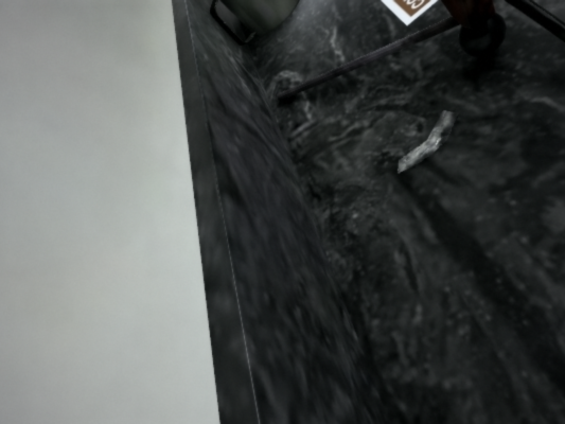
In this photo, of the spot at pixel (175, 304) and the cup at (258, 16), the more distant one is the cup at (258, 16).
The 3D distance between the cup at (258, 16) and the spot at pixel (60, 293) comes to 0.394 meters.
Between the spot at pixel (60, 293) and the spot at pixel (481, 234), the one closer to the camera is the spot at pixel (60, 293).
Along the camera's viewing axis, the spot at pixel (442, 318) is 0.200 meters out.
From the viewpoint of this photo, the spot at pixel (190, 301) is 0.154 meters away.
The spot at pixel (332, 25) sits 0.373 meters from the camera.
